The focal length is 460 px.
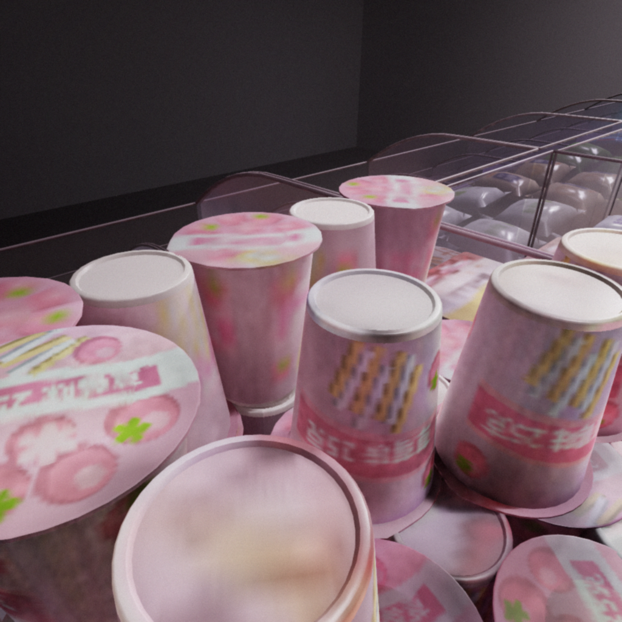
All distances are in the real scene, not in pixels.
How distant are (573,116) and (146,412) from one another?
0.84m

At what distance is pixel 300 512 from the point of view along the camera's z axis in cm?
8.7

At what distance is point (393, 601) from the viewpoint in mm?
150

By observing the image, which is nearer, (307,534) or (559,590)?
(307,534)

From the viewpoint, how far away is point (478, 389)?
0.565ft

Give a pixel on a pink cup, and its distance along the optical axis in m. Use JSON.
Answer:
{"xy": [552, 382], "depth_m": 0.153}

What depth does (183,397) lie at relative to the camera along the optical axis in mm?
114

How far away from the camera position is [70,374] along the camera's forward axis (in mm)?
120

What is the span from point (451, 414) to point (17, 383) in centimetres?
15.3

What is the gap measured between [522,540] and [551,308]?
104 mm

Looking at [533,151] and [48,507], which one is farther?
[533,151]

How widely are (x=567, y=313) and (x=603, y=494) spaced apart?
0.292ft

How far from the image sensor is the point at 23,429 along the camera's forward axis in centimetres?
10.4

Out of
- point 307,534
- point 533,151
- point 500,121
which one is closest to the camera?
point 307,534

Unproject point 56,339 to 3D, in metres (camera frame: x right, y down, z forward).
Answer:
(-0.073, 0.008, 0.133)

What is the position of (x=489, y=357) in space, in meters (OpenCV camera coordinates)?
(0.064, 0.017, 0.165)

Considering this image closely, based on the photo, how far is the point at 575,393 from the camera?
15.4 centimetres

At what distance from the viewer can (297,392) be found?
17.3 centimetres
